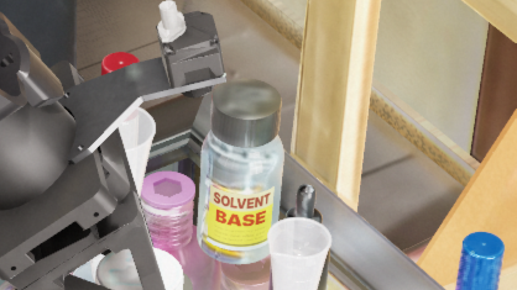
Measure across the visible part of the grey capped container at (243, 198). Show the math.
True size ≈ 5.0 cm
Opposite edges: (199, 195), (279, 201)
Size in the image = √((279 - 199)² + (201 - 195)²) = 80 px
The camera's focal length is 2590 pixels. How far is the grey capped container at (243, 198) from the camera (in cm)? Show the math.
Depth = focal length × true size / size in the image = 2590 × 5.0 / 80 = 161.9 cm
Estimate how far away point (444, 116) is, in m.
3.143
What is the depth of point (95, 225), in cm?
115.9
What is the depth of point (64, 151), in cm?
114.7
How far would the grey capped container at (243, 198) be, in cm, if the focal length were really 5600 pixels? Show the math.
Depth = focal length × true size / size in the image = 5600 × 5.0 / 80 = 350.0 cm
